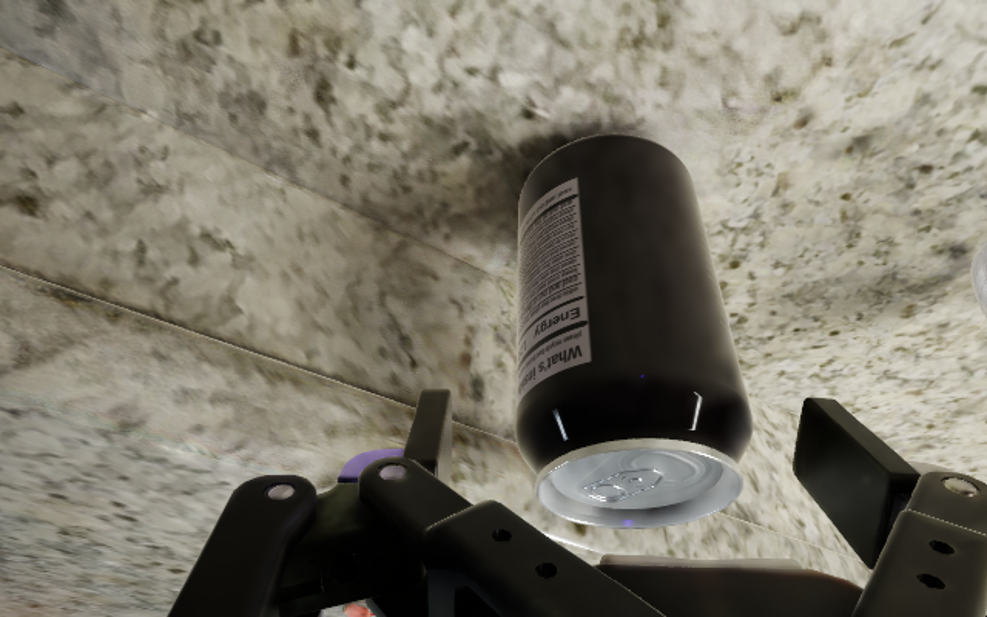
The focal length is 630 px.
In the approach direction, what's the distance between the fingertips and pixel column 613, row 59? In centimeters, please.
6.2 cm
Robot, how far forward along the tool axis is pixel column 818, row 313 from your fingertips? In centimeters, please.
13.4 cm
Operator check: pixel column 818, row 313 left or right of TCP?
Right
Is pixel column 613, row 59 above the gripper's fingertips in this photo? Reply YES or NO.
YES
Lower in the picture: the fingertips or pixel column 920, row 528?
Pixel column 920, row 528
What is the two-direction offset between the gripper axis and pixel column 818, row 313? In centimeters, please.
12.1 cm to the right / 1.3 cm down
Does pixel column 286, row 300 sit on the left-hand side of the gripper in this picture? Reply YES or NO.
YES
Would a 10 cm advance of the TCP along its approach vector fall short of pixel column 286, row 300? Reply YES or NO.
NO
